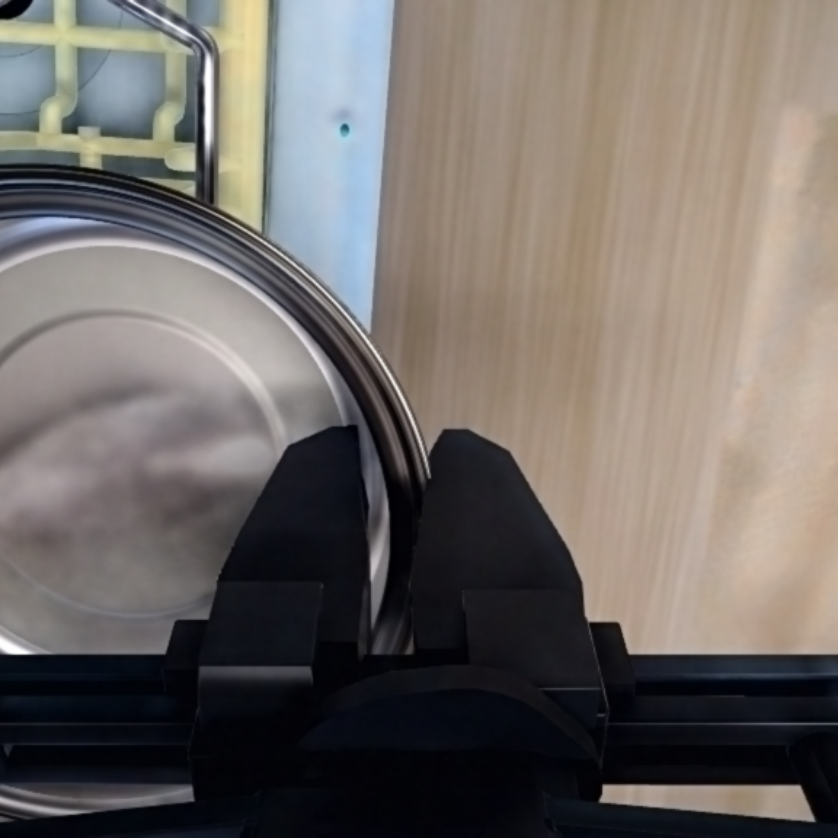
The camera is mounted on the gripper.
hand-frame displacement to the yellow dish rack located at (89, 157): 7.0 cm left; 2.4 cm up; 10.2 cm forward.
